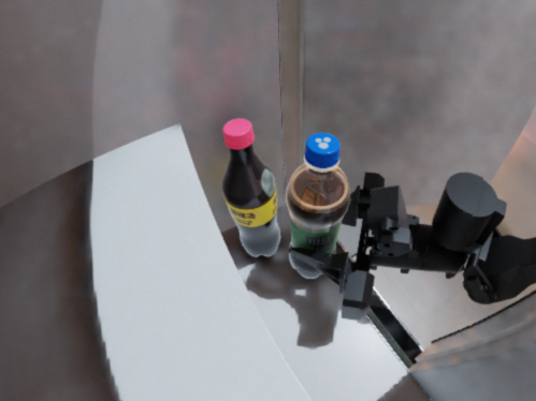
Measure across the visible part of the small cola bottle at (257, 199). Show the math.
Actual size ≈ 6.1 cm
Edge pixels: (226, 202), (276, 198)
Size in the image = √((276 - 226)² + (202 - 198)²) = 50 px
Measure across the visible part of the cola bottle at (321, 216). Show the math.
Actual size ≈ 5.5 cm
Edge pixels: (290, 216), (343, 216)
Size in the image = 343 - 290 = 53 px
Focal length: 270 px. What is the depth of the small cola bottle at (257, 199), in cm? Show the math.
Depth = focal length × actual size / size in the image = 270 × 6.1 / 50 = 32.9 cm
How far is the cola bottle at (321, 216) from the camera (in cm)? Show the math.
Depth = focal length × actual size / size in the image = 270 × 5.5 / 53 = 28.0 cm
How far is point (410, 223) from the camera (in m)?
0.287
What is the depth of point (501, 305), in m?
1.063
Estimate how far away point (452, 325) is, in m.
1.029
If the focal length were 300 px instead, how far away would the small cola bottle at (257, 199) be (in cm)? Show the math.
Depth = focal length × actual size / size in the image = 300 × 6.1 / 50 = 36.6 cm
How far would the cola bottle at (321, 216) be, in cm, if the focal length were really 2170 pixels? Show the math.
Depth = focal length × actual size / size in the image = 2170 × 5.5 / 53 = 225.2 cm
